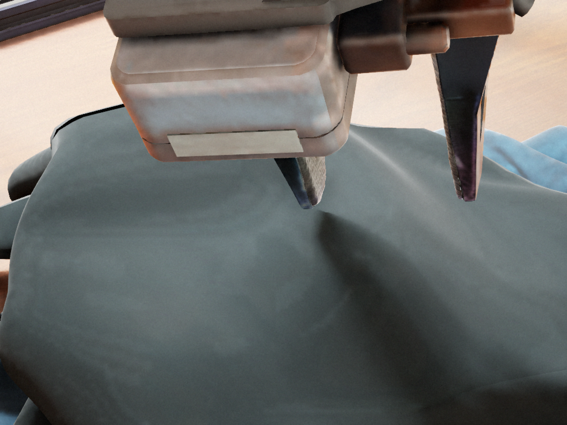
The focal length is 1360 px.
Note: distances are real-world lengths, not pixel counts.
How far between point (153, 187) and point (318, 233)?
0.151 feet

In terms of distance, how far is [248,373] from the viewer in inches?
12.64

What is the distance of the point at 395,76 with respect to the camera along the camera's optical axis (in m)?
0.695

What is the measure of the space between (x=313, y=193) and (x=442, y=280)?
0.044m

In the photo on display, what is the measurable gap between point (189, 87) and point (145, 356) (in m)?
0.091

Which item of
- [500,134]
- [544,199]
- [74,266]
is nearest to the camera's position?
[74,266]

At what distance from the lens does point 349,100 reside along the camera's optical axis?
0.255 meters

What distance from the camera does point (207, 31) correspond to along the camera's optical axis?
24.5cm

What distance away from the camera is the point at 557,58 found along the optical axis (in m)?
0.706

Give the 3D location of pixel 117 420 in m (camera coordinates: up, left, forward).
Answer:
(-0.046, 0.037, 0.301)

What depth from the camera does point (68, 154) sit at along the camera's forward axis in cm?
36.7

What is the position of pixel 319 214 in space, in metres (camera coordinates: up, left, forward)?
(-0.001, -0.010, 0.369)

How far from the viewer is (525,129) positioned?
63.9 centimetres

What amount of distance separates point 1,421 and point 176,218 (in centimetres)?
7.1

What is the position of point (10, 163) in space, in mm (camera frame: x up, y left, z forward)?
(23, 126, 629)

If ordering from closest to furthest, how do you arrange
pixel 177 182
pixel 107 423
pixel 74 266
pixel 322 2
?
pixel 322 2
pixel 107 423
pixel 74 266
pixel 177 182

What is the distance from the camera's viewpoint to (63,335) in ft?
1.025

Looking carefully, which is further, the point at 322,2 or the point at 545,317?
the point at 545,317

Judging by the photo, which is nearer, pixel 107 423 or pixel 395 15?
pixel 395 15

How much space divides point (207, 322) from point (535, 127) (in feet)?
1.132

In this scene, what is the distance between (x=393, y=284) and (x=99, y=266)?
7.6 centimetres

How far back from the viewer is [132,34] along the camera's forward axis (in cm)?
24.9

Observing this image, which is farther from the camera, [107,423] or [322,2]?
[107,423]
